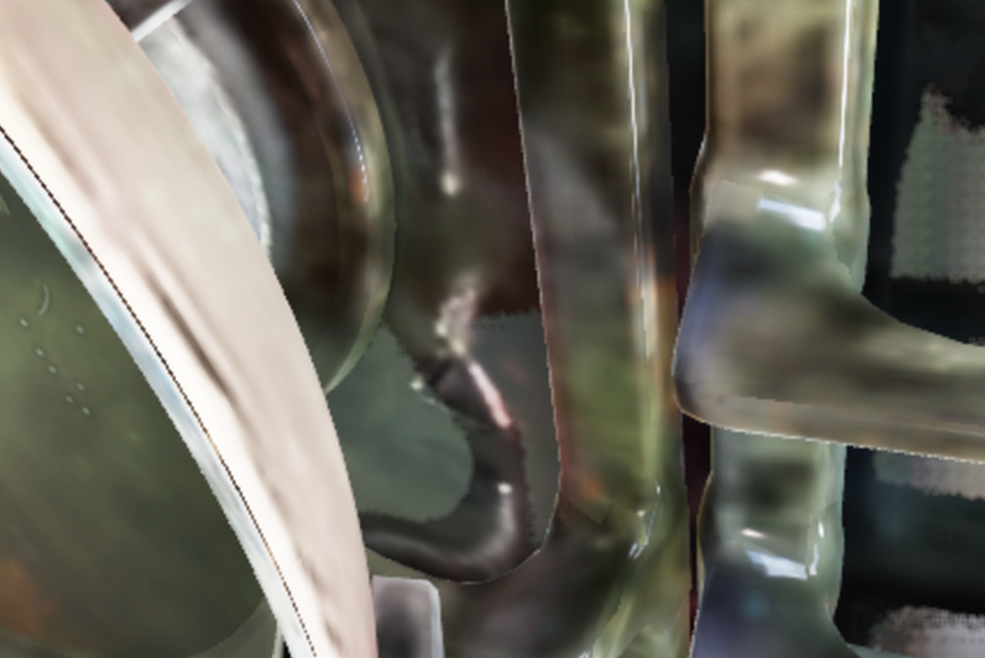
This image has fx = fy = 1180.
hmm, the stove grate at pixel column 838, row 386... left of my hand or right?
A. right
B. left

A

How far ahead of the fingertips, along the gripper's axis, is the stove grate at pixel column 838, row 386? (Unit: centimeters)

0.8 centimeters

